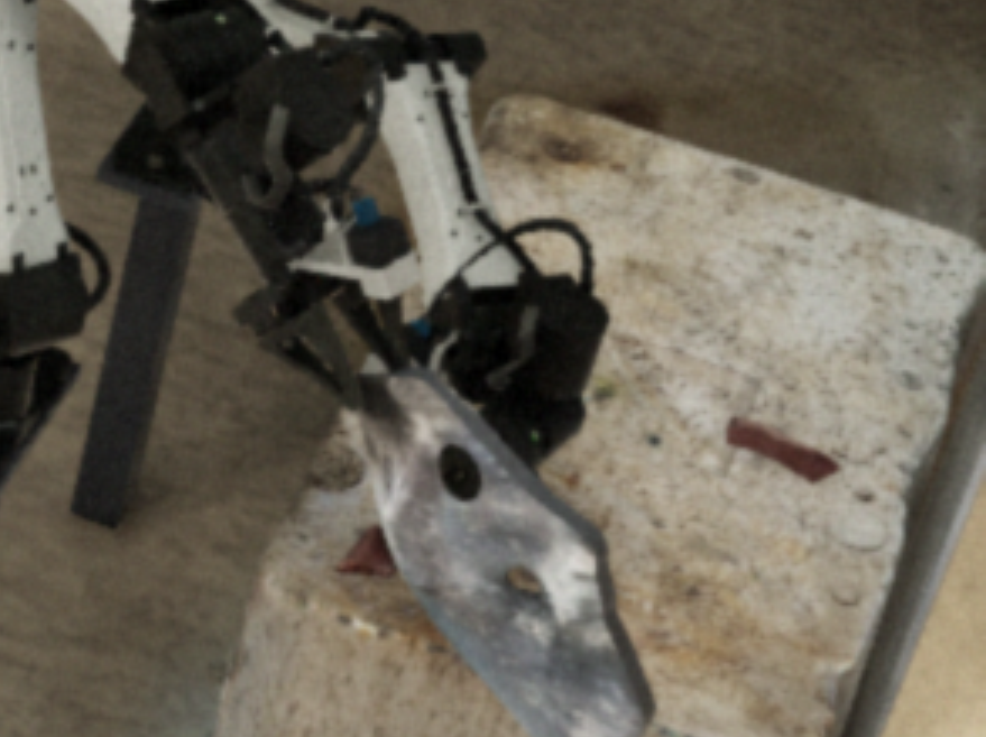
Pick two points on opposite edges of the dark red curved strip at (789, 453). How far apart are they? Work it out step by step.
Real span: about 8.7 cm
Edges: (727, 424), (831, 474)
Span in the image = sqrt((831 - 727)^2 + (474 - 424)^2) = 115 px
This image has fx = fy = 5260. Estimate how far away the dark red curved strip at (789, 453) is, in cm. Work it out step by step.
Depth = focal length * real span / span in the image = 5260 * 8.7 / 115 = 397.9 cm
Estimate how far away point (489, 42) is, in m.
5.10
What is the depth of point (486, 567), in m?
3.47
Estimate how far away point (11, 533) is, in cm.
434.6
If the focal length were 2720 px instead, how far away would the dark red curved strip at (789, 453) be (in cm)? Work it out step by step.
Depth = focal length * real span / span in the image = 2720 * 8.7 / 115 = 205.8 cm
